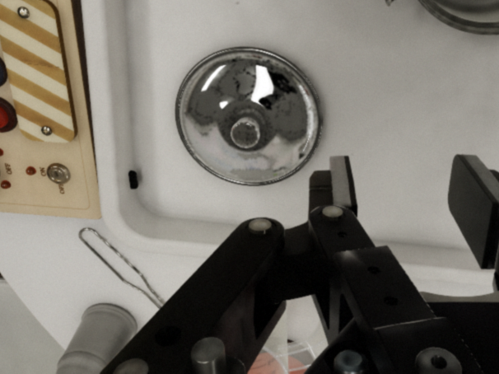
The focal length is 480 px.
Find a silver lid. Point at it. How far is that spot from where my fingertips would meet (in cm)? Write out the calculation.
Where the fingertips would meet: pixel (397, 180), depth ≈ 17.0 cm
Silver lid: pixel (271, 100), depth ≈ 29.0 cm
Ahead = object depth − fingertip depth = 29.0 − 17.0 = 12.0 cm
Right of the fingertips ≈ -5.3 cm
Down from the fingertips ≈ -4.7 cm
Total distance = √(ahead² + right² + down²) = √(12.0² + (-5.3)² + (-4.7)²) = 13.9 cm
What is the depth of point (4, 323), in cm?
86.9
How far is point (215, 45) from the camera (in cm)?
28.7
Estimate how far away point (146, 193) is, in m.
0.338
